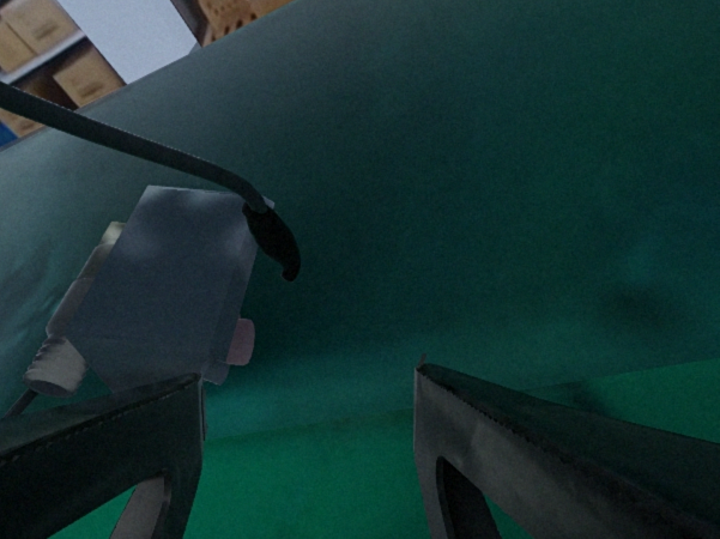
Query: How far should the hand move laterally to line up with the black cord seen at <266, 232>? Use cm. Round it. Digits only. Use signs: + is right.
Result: -2
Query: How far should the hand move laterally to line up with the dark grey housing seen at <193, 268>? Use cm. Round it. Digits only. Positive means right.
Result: -6
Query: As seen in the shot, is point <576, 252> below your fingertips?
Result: no
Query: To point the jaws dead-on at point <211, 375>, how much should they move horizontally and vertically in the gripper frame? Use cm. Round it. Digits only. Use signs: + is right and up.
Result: -4, -4
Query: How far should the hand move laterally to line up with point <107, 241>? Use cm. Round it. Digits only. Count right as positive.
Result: -12
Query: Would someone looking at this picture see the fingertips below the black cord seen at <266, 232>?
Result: yes
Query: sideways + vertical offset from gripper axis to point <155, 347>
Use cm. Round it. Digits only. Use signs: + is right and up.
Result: -6, -3
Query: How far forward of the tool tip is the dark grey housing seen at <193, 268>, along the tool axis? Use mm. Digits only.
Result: 106
